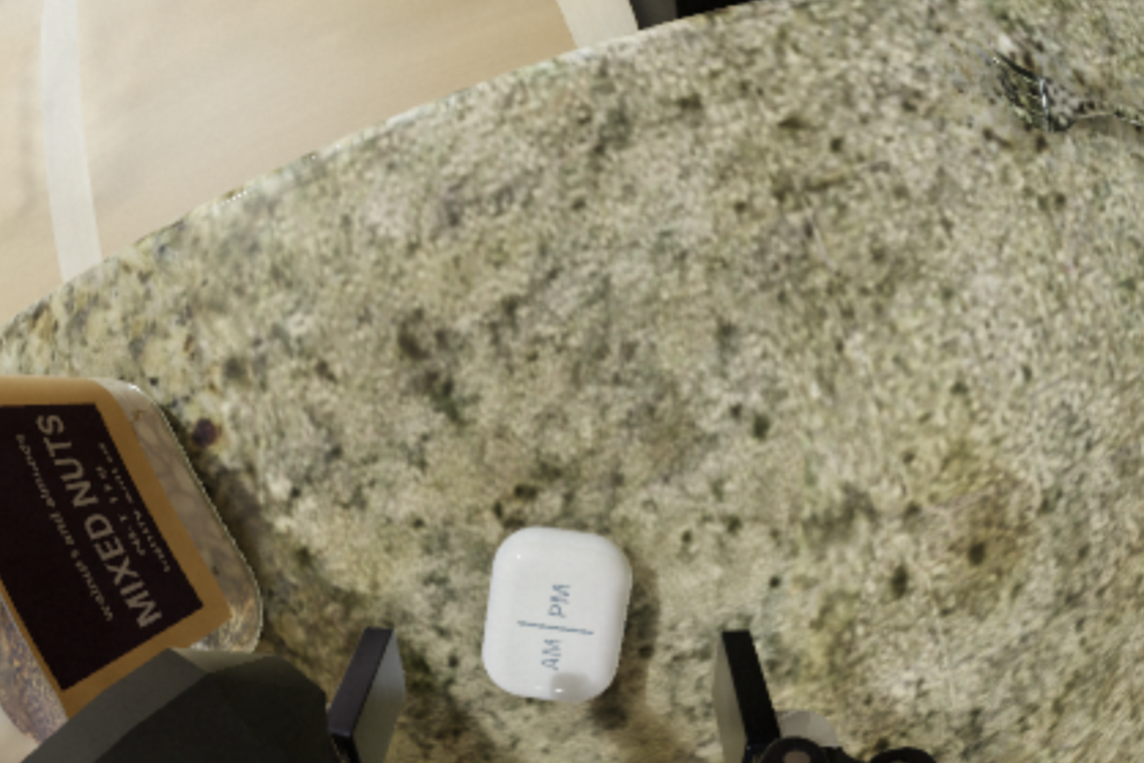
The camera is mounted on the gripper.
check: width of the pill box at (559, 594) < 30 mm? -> no
